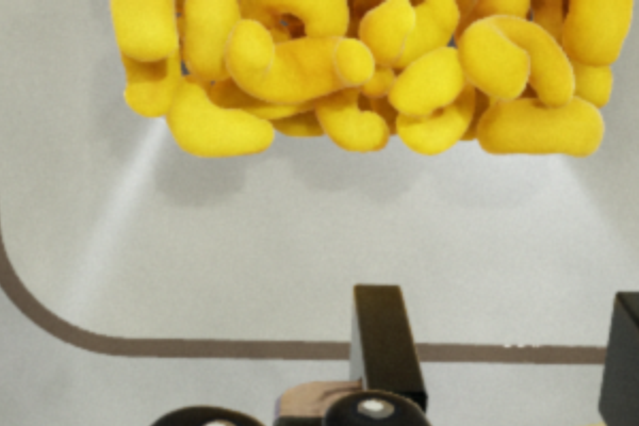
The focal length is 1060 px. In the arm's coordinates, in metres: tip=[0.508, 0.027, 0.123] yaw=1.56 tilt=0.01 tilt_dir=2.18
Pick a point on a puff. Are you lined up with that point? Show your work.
Puff: pixel (346, 62)
Going straight down, the gripper lands at: (416, 127)
Error right in the image ≈ -0.021 m
Error up in the image ≈ 0.020 m
Image right, in the arm's axes = (cos(yaw), sin(yaw)) = (cos(1.56), sin(1.56)) = (0.011, 1.000)
Image up, in the arm's axes = (-sin(yaw), cos(yaw)) = (-1.000, 0.011)
Move = error right × image right + error up × image up = -0.021 × (0.011, 1.000) + 0.020 × (-1.000, 0.011) = (-0.020, -0.021) m
Goal = tip + move = (0.508, 0.027) + (-0.020, -0.021) = (0.488, 0.006) m
Length of the move = √((-0.020)² + (-0.021)²) = 0.029 m
Lined up (within 0.02 m)? 0.029 ≥ 0.02, so no
